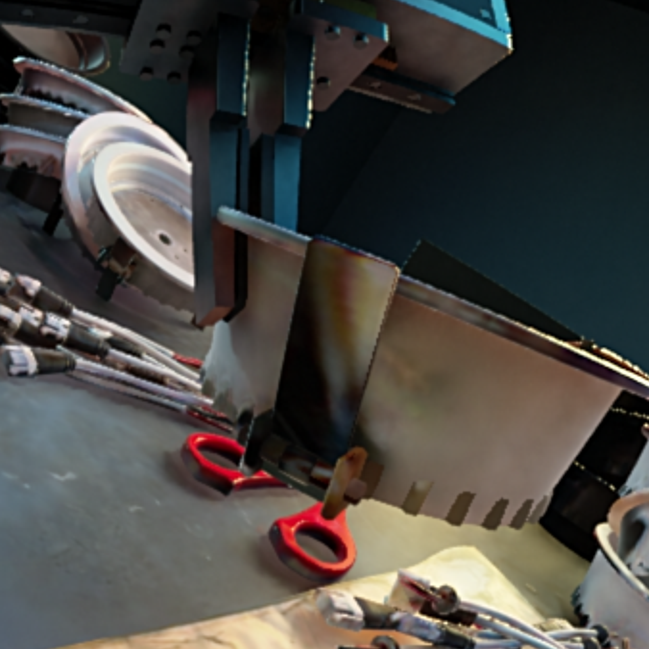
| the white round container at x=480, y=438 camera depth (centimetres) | 11.3 |
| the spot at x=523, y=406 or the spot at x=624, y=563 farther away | spot at x=624, y=563 |
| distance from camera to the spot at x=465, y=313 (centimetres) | 9.8 |
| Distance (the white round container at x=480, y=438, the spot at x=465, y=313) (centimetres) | 2.9 |
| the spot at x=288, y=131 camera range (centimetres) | 13.9 |
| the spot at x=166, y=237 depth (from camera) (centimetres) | 41.4 |
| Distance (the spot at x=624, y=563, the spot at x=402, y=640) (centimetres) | 14.8 |
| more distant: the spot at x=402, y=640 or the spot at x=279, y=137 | spot at x=402, y=640 |
